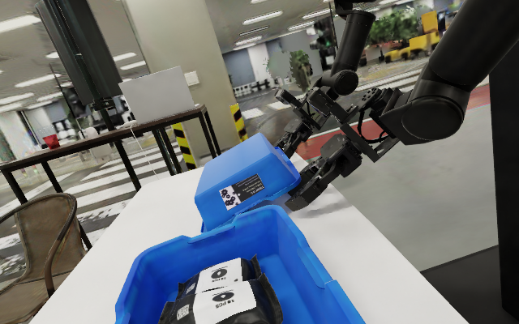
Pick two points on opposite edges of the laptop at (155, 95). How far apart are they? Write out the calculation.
True size ≈ 35.0 cm
Endpoints: (128, 104), (188, 86)
Size in the image = √((188 − 128)² + (104 − 86)²) = 63 px
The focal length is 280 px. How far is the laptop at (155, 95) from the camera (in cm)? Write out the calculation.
Depth = focal length × true size / size in the image = 280 × 35.0 / 63 = 155.6 cm
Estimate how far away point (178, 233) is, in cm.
62.7
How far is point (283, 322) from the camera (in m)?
0.331
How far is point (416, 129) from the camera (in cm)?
40.7
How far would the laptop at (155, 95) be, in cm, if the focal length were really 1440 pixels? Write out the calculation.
Depth = focal length × true size / size in the image = 1440 × 35.0 / 63 = 800.0 cm
